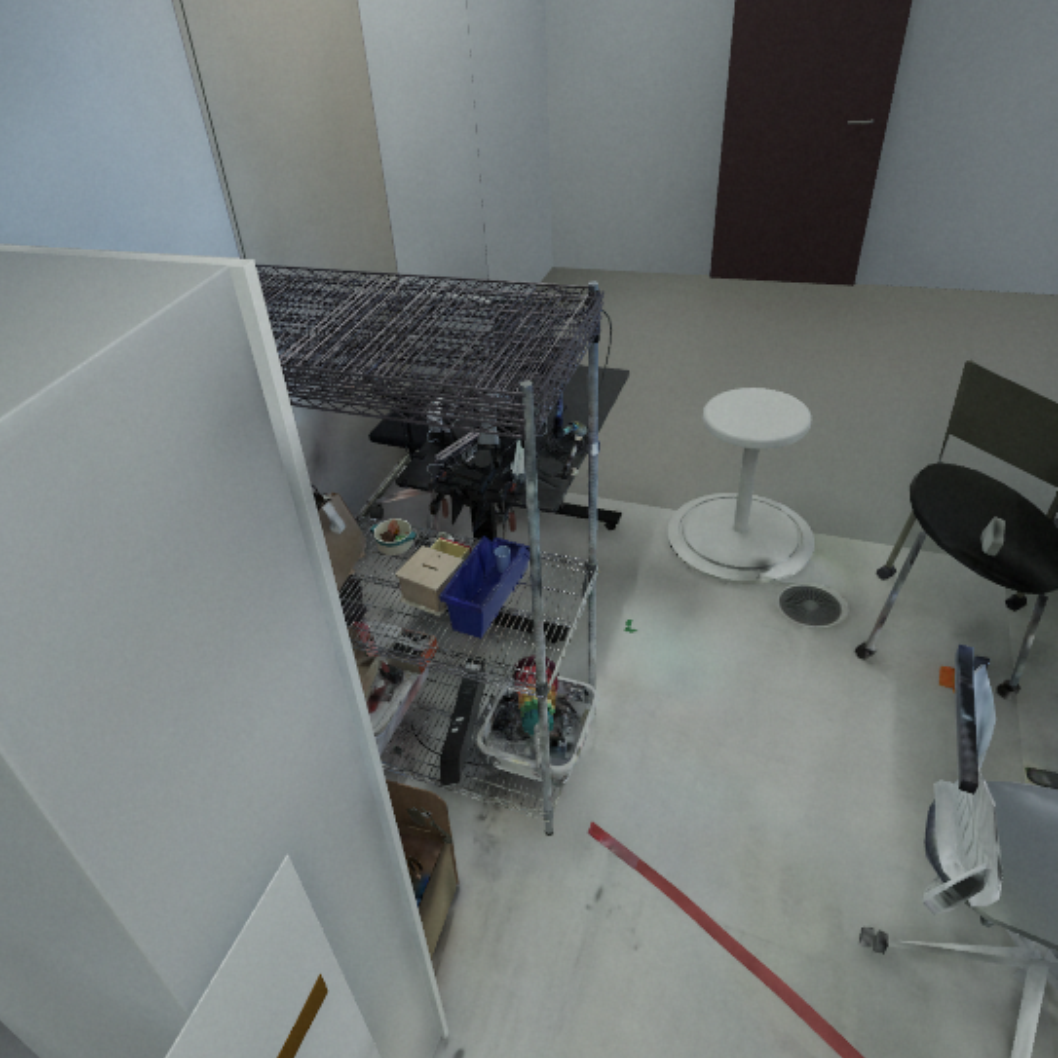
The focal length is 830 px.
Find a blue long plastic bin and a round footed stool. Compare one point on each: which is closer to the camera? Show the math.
Blue long plastic bin: pixel (488, 585), depth ≈ 253.6 cm
Round footed stool: pixel (776, 550), depth ≈ 348.0 cm
Comparison: 253.6 < 348.0
Answer: blue long plastic bin
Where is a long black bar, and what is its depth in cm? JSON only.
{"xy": [454, 749], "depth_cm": 263.1}
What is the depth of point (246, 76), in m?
2.835
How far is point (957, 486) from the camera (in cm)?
279.1
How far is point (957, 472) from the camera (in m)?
2.847
